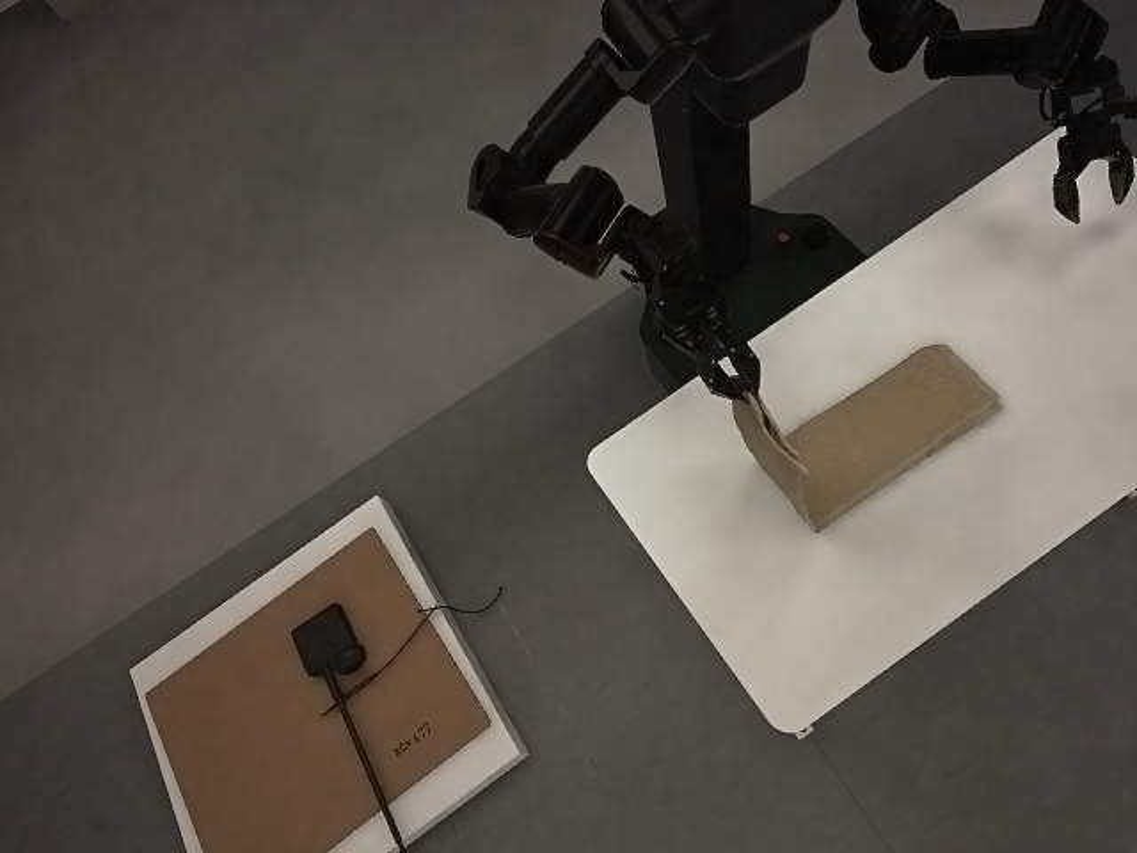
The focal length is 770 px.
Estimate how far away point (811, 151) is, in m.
2.593
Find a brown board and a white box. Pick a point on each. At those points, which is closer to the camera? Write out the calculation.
Brown board: at (262, 750), depth ≈ 205.9 cm
White box: at (363, 516), depth ≈ 229.2 cm
Comparison: 205.9 < 229.2
Closer: brown board
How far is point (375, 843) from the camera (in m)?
1.910
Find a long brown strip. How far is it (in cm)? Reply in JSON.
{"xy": [899, 432], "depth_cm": 133.4}
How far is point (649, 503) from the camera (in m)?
1.393
